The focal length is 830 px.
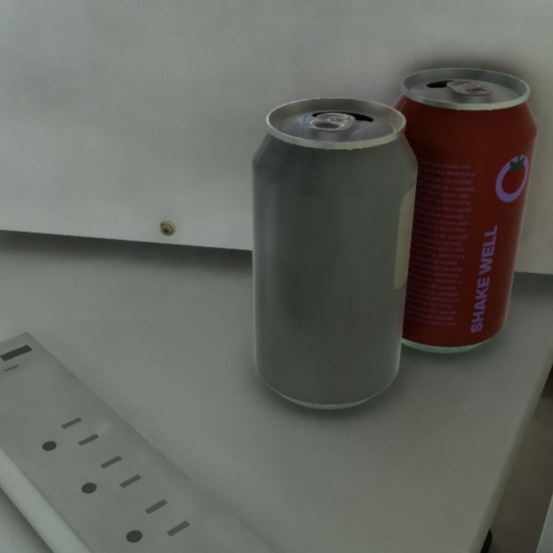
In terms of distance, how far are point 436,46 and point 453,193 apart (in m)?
0.082

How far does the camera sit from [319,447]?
0.339 m

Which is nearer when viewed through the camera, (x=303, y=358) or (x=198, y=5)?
(x=303, y=358)

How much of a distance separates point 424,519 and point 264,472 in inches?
2.54

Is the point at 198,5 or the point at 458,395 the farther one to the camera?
the point at 198,5

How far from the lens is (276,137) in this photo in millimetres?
311

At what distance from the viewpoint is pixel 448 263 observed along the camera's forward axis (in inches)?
14.44

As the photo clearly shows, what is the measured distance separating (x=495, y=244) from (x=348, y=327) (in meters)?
0.083

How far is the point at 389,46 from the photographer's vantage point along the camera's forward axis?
0.394 metres

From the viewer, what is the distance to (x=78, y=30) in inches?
16.43

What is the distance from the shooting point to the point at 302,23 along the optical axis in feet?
1.299

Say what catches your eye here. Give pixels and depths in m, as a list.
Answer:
- gray can (353, 271): 0.319 m

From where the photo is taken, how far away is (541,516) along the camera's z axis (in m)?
1.316

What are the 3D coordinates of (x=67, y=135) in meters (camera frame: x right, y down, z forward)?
(-0.113, -0.076, 0.447)

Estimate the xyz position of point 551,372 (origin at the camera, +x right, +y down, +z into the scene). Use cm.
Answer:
(54.0, 19.0, 163.5)

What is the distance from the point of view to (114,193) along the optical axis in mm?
459

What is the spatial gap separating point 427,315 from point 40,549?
19.6cm

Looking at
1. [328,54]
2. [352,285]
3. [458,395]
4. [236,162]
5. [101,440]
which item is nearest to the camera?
[101,440]
